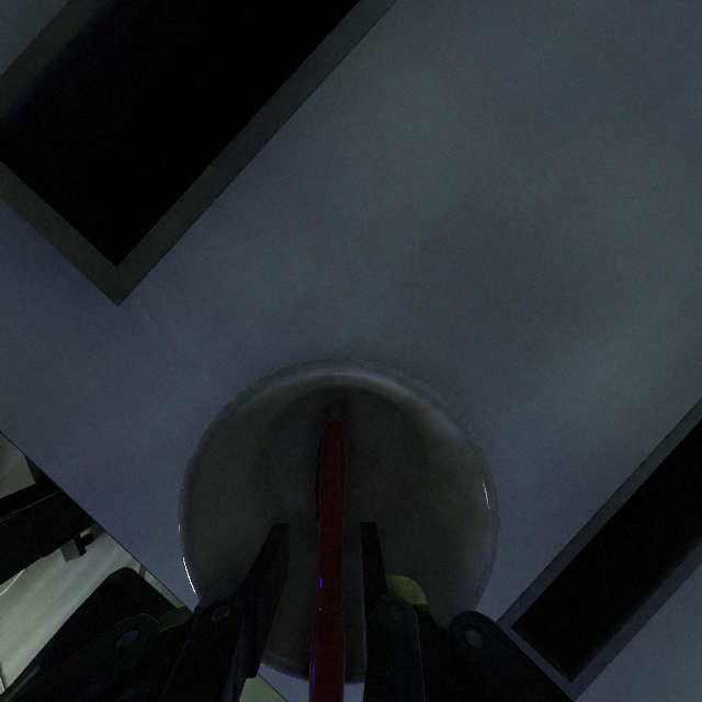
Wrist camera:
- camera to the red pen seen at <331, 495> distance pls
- 110 mm from the camera.
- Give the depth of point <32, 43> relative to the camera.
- Close to 157 mm.
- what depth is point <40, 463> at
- The camera is 156 mm from point <40, 463>.
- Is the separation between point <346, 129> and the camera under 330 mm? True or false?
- True
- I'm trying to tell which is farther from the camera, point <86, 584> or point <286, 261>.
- Point <86, 584> is the more distant one.
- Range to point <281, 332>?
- Maybe 155 mm.
